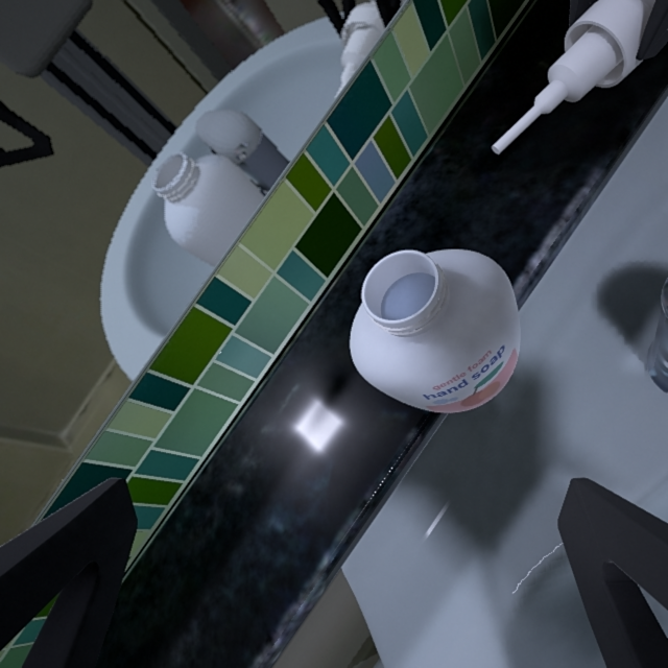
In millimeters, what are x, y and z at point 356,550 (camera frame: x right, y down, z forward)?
(15, 148, 296)

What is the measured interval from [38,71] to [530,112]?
244 mm

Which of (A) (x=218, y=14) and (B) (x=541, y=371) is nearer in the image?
(A) (x=218, y=14)

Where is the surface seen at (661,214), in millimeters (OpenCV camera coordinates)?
(231, -85, 307)

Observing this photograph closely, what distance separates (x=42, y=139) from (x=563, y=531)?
22.1 centimetres

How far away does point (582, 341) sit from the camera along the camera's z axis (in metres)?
0.302

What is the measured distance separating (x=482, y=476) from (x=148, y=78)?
29.6 centimetres

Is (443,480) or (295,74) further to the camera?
(443,480)

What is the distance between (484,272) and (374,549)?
0.208m

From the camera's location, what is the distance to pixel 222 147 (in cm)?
22.5

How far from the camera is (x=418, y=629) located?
0.281 meters

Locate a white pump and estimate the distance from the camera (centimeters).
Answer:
[605,60], 23.8 centimeters

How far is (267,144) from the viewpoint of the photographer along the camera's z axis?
24.1cm

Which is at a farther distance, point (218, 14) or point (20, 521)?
point (20, 521)

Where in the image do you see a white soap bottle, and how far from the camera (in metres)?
(452, 317), 0.184 metres

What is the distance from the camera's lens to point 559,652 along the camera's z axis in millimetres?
284

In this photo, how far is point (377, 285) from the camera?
0.199 meters

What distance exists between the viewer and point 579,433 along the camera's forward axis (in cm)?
28.6

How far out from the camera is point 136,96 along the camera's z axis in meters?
0.190
